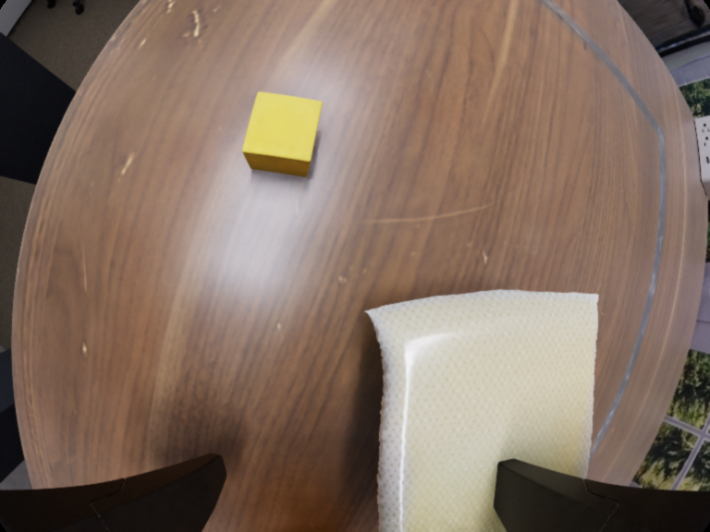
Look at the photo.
Prompt: If I drew a straight line from the spot at pixel (365,420) to the yellow block seen at (275,115), how long would it be (millimetres)? Use a full sentence.
Response: The direct distance between the spot at pixel (365,420) and the yellow block seen at (275,115) works out to 140 millimetres.

Prompt: distance from camera to the spot at pixel (45,384) (millimetres)? Use a full sentence.
Response: The depth of the spot at pixel (45,384) is 97 millimetres.

Prompt: How far from the camera would you say the yellow block seen at (275,115) is (millimetres)? Use a full sentence.
Response: The depth of the yellow block seen at (275,115) is 95 millimetres.

